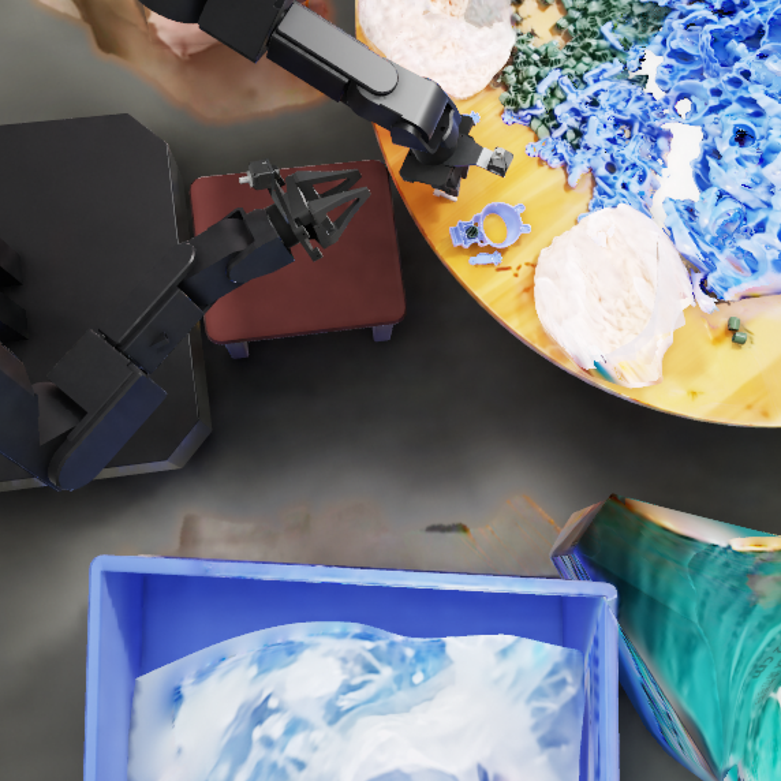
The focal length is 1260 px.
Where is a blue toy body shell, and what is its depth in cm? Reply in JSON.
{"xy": [512, 236], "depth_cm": 169.9}
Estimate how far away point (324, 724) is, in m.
2.00
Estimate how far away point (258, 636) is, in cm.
206.2
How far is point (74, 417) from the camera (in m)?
1.47
